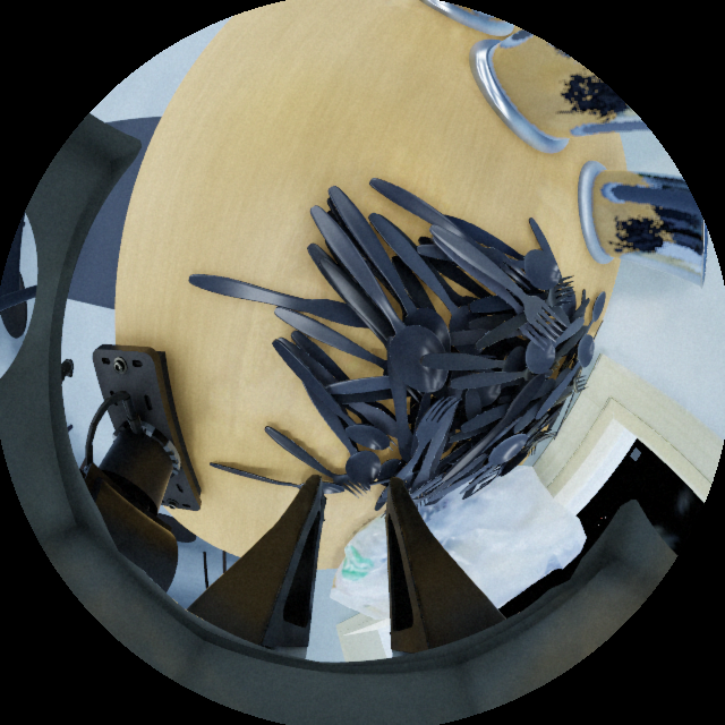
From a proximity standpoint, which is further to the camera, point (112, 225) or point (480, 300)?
point (112, 225)

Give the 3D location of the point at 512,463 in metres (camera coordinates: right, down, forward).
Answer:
(0.193, 0.130, 0.271)

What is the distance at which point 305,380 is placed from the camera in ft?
0.59

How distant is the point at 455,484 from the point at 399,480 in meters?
0.23

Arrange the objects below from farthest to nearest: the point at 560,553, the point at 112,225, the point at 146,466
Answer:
the point at 112,225 > the point at 560,553 > the point at 146,466

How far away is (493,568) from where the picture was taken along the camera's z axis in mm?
202

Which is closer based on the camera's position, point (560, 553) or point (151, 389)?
point (151, 389)

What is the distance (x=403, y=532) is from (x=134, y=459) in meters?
0.20

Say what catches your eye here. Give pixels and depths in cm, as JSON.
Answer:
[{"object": "silver metal container", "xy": [610, 216], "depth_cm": 16.0}, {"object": "dark blue knife", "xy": [339, 308], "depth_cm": 18.6}]

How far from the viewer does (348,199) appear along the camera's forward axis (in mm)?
137

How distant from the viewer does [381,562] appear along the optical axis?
11.09 inches

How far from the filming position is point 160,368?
15.2cm

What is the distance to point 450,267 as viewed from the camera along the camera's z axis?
0.19m

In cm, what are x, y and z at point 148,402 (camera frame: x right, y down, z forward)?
(-17.6, 3.3, 15.7)

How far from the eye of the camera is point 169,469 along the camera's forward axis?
0.16 metres

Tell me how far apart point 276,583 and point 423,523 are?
0.04 m

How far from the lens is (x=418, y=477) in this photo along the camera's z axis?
246mm

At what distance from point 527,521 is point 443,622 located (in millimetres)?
346
